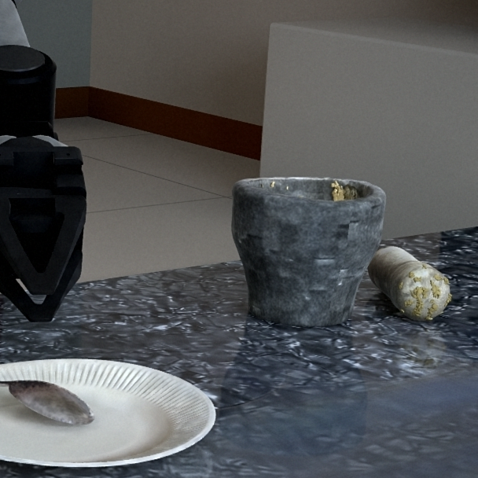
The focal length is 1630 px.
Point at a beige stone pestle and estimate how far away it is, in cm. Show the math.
Pixel: (403, 273)
Endpoints: (394, 304), (422, 262)
Size in the image = √((422 - 394)² + (304 - 262)²) = 50 px
Physical size ≈ 3.7 cm
Distance = focal length × physical size / size in the image = 1630 × 3.7 / 50 = 120.6 cm
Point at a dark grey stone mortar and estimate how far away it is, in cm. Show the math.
Pixel: (295, 264)
Endpoints: (237, 251), (376, 251)
Size in the image = 376 - 237 = 139 px
Physical size ≈ 9.8 cm
Distance = focal length × physical size / size in the image = 1630 × 9.8 / 139 = 114.9 cm
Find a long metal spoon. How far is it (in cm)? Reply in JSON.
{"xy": [50, 406], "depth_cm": 93.6}
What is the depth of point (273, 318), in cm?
116.6
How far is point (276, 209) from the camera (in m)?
1.13
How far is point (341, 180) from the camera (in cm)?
120.0
